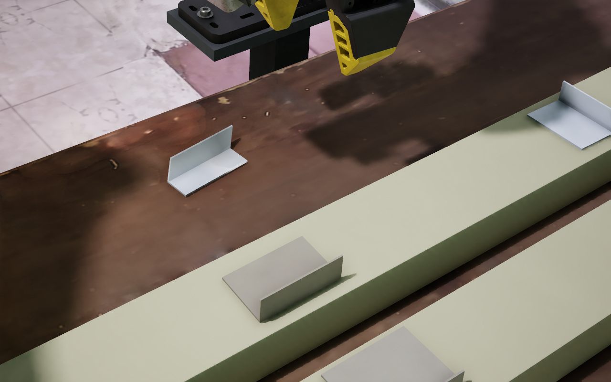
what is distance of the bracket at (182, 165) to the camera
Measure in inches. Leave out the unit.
34.7
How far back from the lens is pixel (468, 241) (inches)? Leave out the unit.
31.8
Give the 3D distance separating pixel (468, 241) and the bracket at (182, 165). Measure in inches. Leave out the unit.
9.1
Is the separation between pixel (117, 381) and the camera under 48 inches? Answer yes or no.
yes
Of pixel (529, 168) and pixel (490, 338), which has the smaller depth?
pixel (490, 338)
